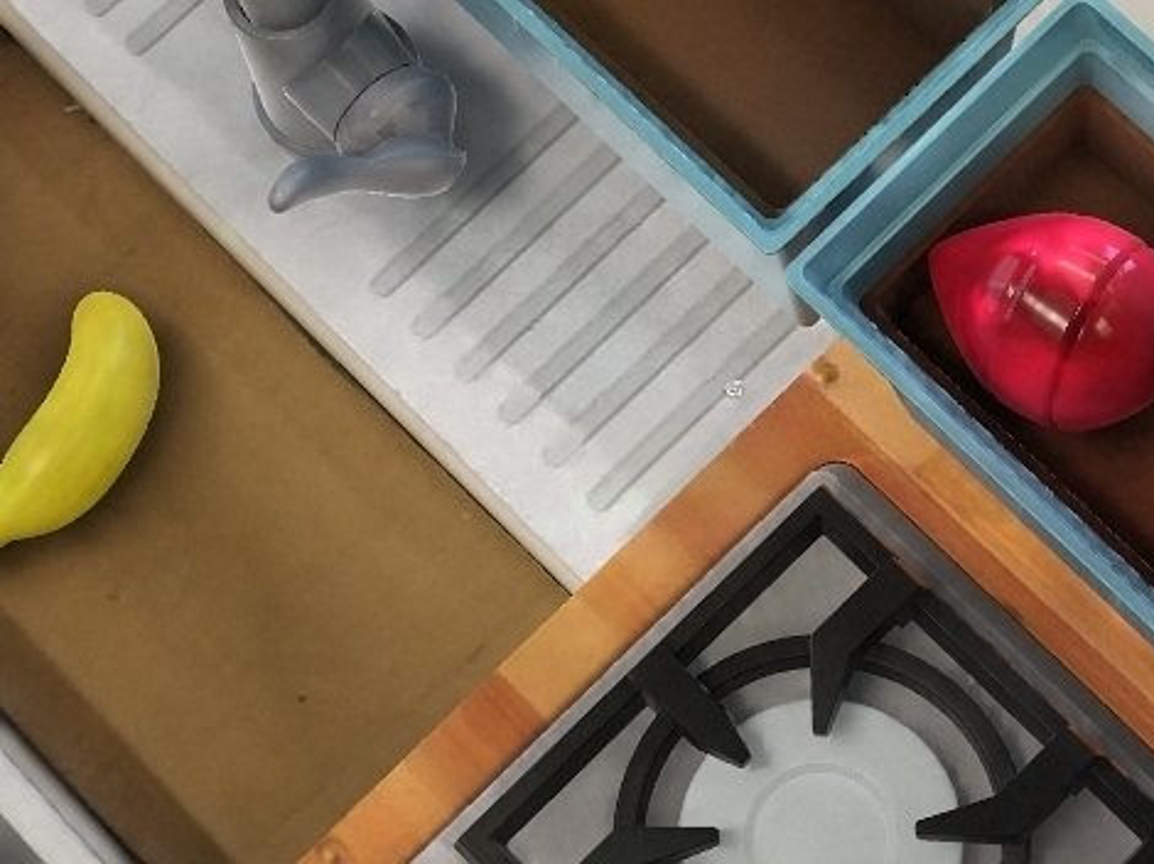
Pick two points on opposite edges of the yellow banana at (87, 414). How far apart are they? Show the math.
Physical span ≈ 7.9 cm
Edge pixels: (29, 537), (139, 309)
Span in the image = √((139 − 29)² + (537 − 309)²) = 253 px
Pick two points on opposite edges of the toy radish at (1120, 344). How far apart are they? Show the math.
Physical span ≈ 4.4 cm
Edge pixels: (1108, 424), (1138, 238)
Span in the image = √((1138 − 1108)² + (424 − 238)²) = 188 px
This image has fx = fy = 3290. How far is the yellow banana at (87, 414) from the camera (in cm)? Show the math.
Depth = focal length × physical span ÷ span in the image = 3290 × 7.9 ÷ 253 = 102.7 cm
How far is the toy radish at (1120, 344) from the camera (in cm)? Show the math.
Depth = focal length × physical span ÷ span in the image = 3290 × 4.4 ÷ 188 = 77.0 cm
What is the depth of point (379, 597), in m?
1.016
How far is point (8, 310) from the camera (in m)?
1.058
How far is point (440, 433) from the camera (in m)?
0.933
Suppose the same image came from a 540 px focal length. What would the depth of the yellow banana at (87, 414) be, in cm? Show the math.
Depth = focal length × physical span ÷ span in the image = 540 × 7.9 ÷ 253 = 16.9 cm
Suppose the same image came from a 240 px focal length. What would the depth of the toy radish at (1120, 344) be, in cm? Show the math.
Depth = focal length × physical span ÷ span in the image = 240 × 4.4 ÷ 188 = 5.6 cm
